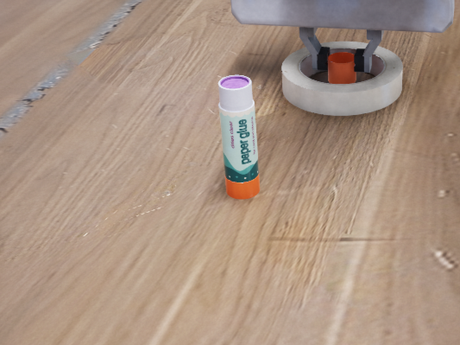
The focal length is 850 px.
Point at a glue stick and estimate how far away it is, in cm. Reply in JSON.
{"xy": [233, 123], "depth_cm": 62.7}
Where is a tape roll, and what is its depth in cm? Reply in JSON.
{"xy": [297, 80], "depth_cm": 78.3}
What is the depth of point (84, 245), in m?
0.621
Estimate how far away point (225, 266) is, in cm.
59.3
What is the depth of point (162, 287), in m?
0.577
